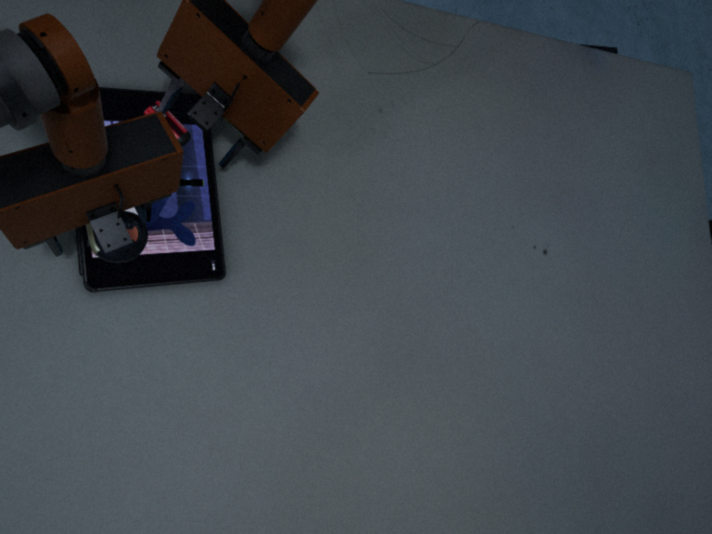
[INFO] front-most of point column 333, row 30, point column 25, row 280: Point column 25, row 280.
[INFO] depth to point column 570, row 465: 36.8 inches.
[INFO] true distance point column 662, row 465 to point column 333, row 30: 42.5 inches.
